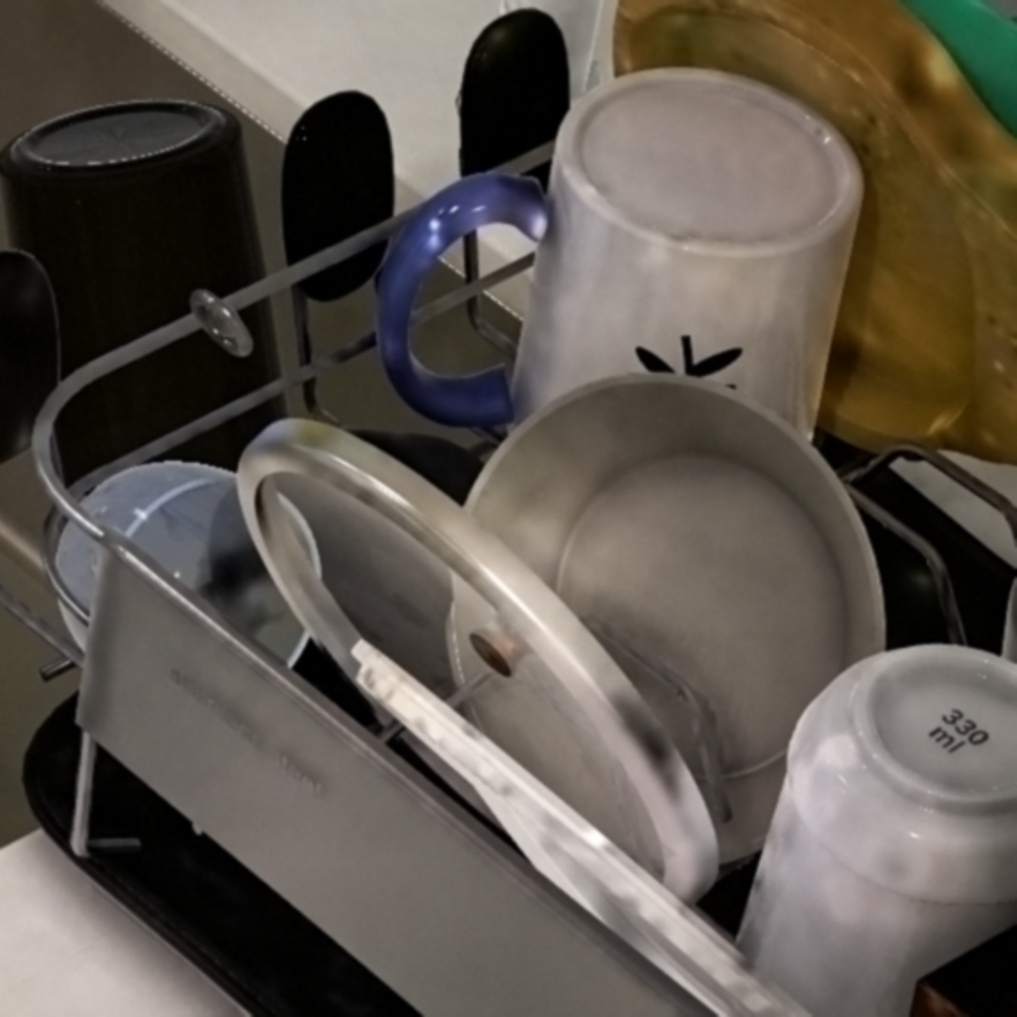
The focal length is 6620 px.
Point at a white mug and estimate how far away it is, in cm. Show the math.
Pixel: (700, 283)
Opposite edges: (394, 244), (849, 257)
Apparent span = √((849 - 394)² + (257 - 244)²) = 455 px
Real span ≈ 11.8 cm
Depth = focal length × real span / apparent span = 6620 × 11.8 / 455 = 171.7 cm
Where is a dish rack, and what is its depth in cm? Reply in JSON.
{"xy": [210, 754], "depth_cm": 163.0}
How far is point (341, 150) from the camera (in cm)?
176.2
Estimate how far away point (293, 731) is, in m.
1.600
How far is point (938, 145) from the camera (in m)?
1.691
